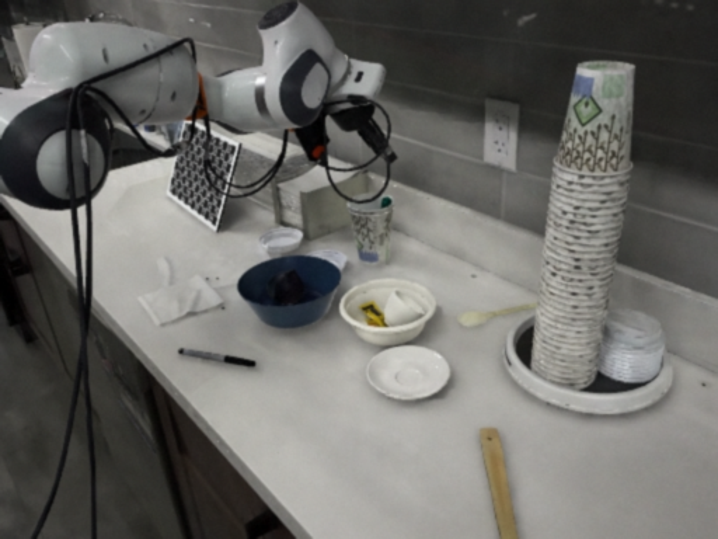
Input: If I'm looking through this camera, how far away is the plastic lid located at (635, 331)? I need it in metres. A rough figure will do.
Output: Looking through the camera, the plastic lid located at (635, 331) is about 0.87 metres away.
Input: Work out which of pixel (170, 200) and pixel (633, 434) is closer to the camera.
Output: Of pixel (170, 200) and pixel (633, 434), the one in front from the camera's view is pixel (633, 434).
Input: Which is the more faraway one, pixel (100, 177) or the small white dish located at (418, 367)?
Output: Looking at pixel (100, 177) and the small white dish located at (418, 367), the one further back is the small white dish located at (418, 367).
Input: Which lies at a shorter distance from the camera: pixel (567, 411) or pixel (2, 472)?
Output: In this photo, of pixel (567, 411) and pixel (2, 472), the one closer to the camera is pixel (567, 411).
Input: Is distance camera to pixel (220, 518) smaller than 3 metres? Reply YES or NO.
Output: YES.
Input: Length of the straight line joining the small white dish located at (418, 367) and the plastic lid located at (635, 331)? I need it in metres. A rough figure will do.
Output: Going straight from the small white dish located at (418, 367) to the plastic lid located at (635, 331) covers 0.31 metres.
